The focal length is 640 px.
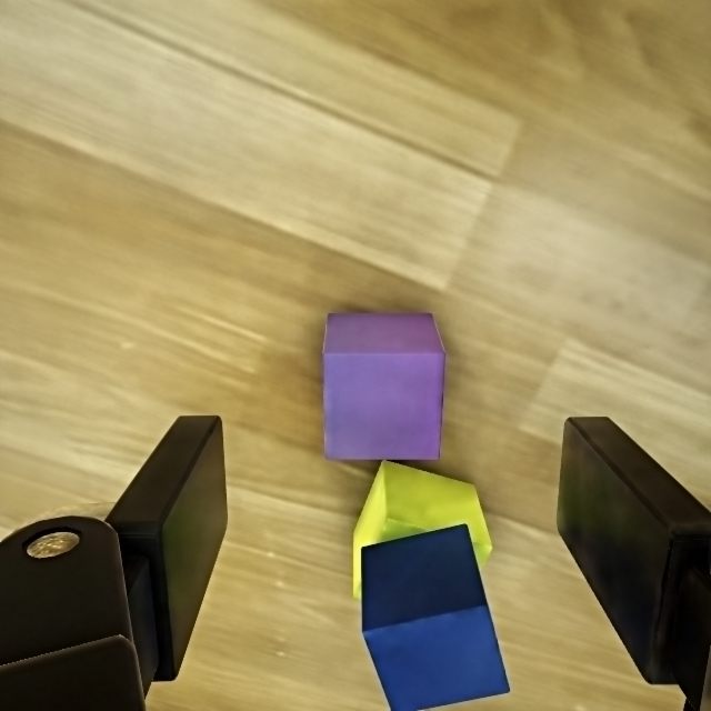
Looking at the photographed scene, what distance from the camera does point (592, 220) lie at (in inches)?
5.67

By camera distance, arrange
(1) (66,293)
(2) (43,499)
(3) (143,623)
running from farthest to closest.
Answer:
1. (2) (43,499)
2. (1) (66,293)
3. (3) (143,623)

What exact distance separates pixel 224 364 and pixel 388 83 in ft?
0.247

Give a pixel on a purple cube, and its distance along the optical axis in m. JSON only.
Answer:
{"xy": [397, 407], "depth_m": 0.134}

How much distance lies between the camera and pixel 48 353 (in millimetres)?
157

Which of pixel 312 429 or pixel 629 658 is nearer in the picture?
pixel 312 429

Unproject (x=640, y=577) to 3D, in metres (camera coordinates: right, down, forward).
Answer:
(0.036, 0.028, 0.079)

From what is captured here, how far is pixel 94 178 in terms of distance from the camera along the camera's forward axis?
0.461 ft

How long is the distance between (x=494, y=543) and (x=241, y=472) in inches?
2.91

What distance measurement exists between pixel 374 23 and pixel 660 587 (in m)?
0.113

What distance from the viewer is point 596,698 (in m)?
0.204

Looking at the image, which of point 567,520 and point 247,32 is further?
point 247,32

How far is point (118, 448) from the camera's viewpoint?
0.167 meters

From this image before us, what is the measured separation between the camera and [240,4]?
127mm

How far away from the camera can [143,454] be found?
168 millimetres

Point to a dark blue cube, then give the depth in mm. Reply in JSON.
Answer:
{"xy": [450, 633], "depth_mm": 124}

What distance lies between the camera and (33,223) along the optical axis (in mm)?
144

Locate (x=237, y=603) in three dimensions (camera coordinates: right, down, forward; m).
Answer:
(-0.035, 0.074, 0.188)
